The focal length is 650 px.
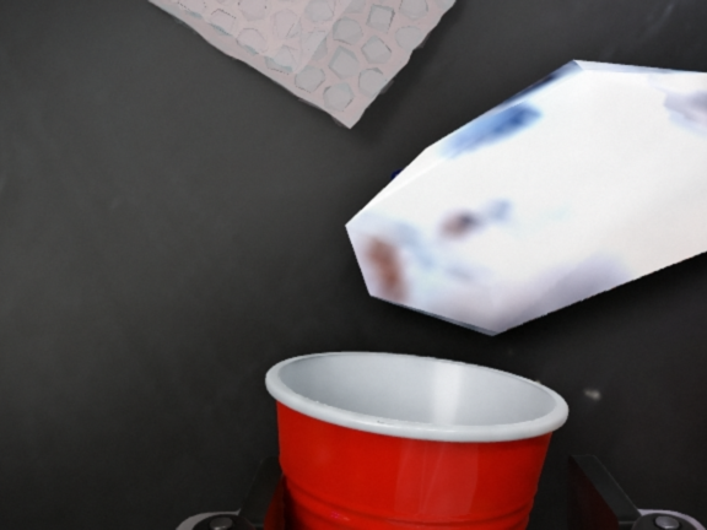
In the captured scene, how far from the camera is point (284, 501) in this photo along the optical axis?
6.21 inches

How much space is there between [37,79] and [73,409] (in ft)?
0.360

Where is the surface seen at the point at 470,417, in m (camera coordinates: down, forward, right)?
(0.046, 0.193, 0.035)

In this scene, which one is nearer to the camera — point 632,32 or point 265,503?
point 265,503

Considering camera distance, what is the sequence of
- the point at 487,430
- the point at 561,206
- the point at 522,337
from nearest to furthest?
the point at 487,430
the point at 561,206
the point at 522,337

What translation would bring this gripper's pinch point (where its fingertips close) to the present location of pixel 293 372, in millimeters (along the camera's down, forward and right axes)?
(-29, 2, -36)

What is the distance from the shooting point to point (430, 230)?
184 millimetres

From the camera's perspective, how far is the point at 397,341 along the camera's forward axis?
0.206 m

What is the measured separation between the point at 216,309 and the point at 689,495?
159mm

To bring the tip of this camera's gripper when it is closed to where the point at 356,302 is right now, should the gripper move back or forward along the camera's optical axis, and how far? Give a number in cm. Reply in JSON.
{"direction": "forward", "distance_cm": 3.1}

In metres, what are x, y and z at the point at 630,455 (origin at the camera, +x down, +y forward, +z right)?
(0.060, 0.199, 0.087)

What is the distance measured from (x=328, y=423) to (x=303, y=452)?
0.012m

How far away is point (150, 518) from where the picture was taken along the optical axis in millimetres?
204

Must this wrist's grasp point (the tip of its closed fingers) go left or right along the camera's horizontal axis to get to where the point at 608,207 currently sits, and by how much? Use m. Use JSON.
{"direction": "right", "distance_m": 0.052}

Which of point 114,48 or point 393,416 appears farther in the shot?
point 114,48

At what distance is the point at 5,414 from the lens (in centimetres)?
20.9

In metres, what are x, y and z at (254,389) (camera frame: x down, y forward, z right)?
(0.039, 0.207, -0.031)

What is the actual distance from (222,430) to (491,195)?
110 millimetres

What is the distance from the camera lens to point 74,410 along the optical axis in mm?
209

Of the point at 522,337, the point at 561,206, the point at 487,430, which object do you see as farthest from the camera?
the point at 522,337

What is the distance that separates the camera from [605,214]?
0.588ft

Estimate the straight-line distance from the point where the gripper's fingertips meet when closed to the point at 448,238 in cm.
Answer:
6.7

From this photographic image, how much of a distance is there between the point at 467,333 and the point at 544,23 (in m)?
0.108

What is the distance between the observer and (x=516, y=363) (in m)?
0.204

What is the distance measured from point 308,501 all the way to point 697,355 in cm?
13.4

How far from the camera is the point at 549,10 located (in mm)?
217

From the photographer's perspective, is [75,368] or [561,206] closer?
[561,206]
